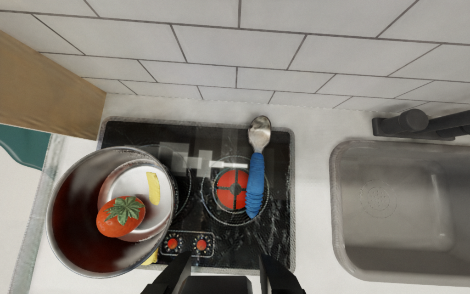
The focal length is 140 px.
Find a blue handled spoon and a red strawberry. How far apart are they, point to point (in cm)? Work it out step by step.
Blue handled spoon: at (257, 176), depth ≈ 17.1 cm
Red strawberry: at (122, 217), depth ≈ 13.7 cm
Gap in the image plane ≈ 14.5 cm
Depth gap = 17.1 - 13.7 = 3.4 cm
Distance = √(gap in the image plane² + depth gap²) = √(14.5² + 3.4²) = 14.9 cm
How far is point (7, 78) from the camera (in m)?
0.116
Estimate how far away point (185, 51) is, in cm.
12.0
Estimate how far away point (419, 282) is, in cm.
16.8
